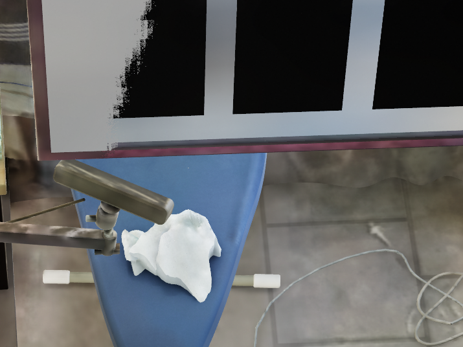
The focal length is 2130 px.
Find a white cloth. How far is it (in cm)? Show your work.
Pixel: (184, 234)
Edge pixels: (159, 277), (187, 209)
Apparent span = sqrt((187 - 159)^2 + (277 - 209)^2) = 74 px
Physical span: about 11.5 cm
Distance = focal length * physical span / apparent span = 2130 * 11.5 / 74 = 331.0 cm
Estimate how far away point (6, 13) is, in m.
4.11
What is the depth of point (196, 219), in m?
3.30
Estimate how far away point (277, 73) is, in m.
2.67
